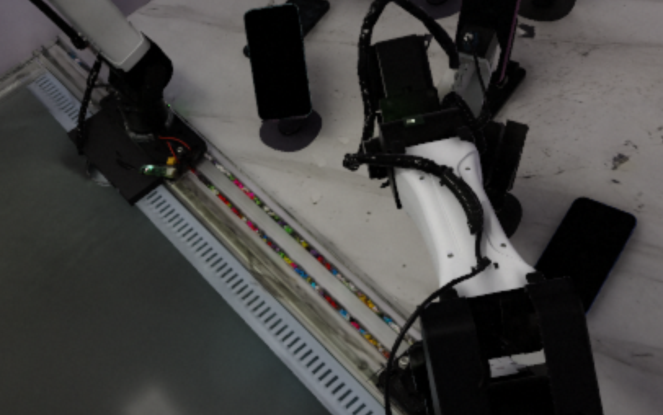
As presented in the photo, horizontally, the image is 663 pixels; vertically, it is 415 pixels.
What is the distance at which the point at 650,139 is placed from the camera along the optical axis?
3.534 ft

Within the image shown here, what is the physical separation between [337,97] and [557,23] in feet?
1.057

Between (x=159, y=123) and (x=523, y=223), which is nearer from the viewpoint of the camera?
(x=523, y=223)

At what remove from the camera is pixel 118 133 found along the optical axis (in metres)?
1.204

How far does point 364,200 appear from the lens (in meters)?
1.083

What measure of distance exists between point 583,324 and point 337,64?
2.593ft

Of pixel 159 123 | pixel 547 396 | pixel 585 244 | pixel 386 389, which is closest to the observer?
pixel 386 389

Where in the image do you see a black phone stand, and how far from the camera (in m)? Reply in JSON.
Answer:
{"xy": [507, 90], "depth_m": 1.145}

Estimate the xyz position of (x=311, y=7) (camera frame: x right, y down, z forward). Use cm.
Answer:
(-3.2, -30.7, 129.9)

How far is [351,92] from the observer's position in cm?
119.7

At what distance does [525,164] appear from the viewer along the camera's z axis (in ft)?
3.548

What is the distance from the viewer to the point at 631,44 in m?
1.174

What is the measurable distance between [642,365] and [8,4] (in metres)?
1.018

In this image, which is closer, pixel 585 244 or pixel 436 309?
pixel 436 309

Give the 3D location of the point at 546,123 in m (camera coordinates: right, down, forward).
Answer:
(0.270, -0.108, 1.115)

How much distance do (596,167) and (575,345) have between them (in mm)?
599

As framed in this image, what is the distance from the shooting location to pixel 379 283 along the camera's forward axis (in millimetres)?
1008

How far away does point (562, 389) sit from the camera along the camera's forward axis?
51.0 cm
